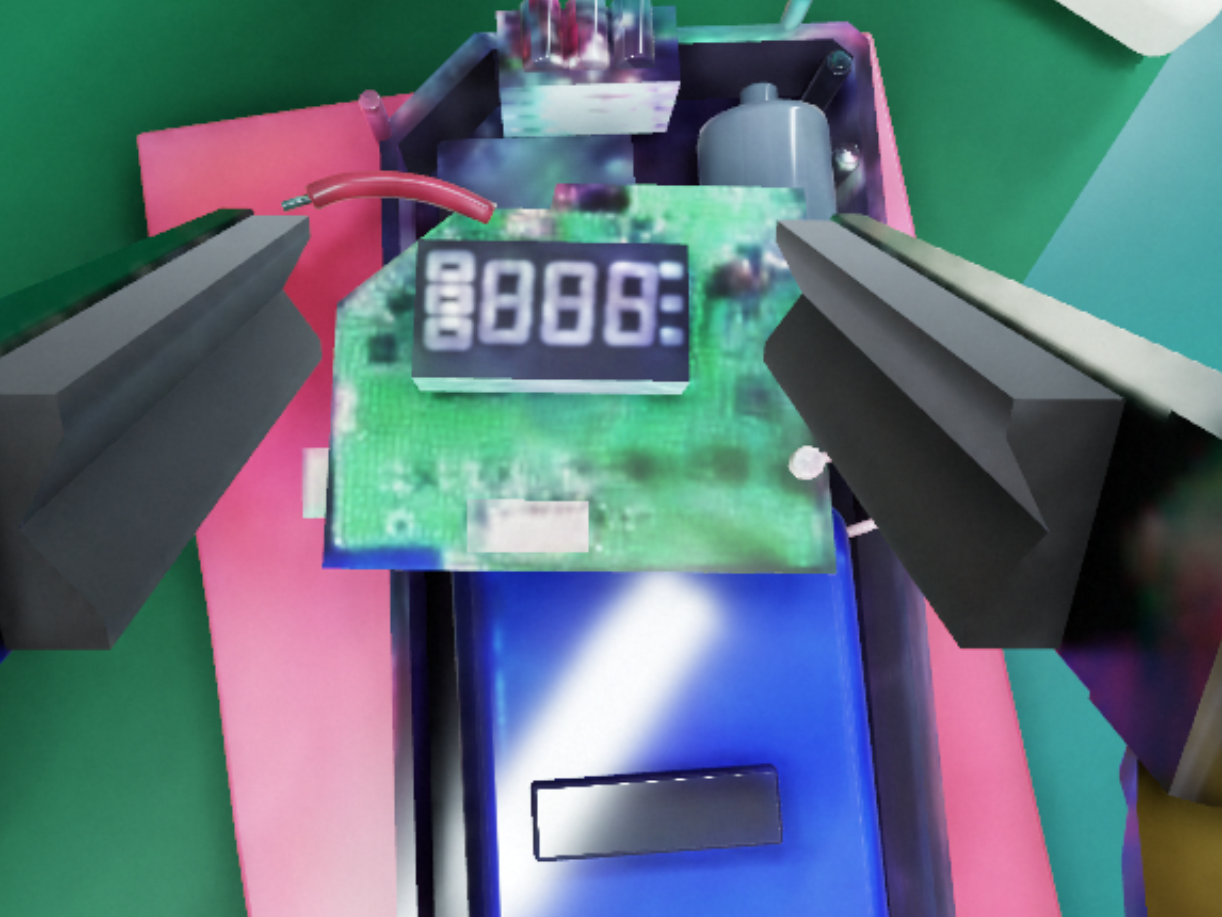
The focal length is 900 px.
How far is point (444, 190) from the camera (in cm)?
15.7
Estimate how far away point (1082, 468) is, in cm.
6.2
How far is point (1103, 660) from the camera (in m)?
0.062
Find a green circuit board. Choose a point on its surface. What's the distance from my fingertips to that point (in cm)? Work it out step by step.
Where the fingertips would meet: pixel (544, 279), depth ~ 13.1 cm
Green circuit board: pixel (570, 436), depth ~ 15.5 cm
Forward = object depth - fingertip depth = 15.5 - 13.1 = 2.4 cm
Right of the fingertips ~ 0.4 cm
Down from the fingertips ~ 2.3 cm
Distance = sqrt(forward**2 + right**2 + down**2) = sqrt(2.4**2 + 0.4**2 + 2.3**2) = 3.3 cm
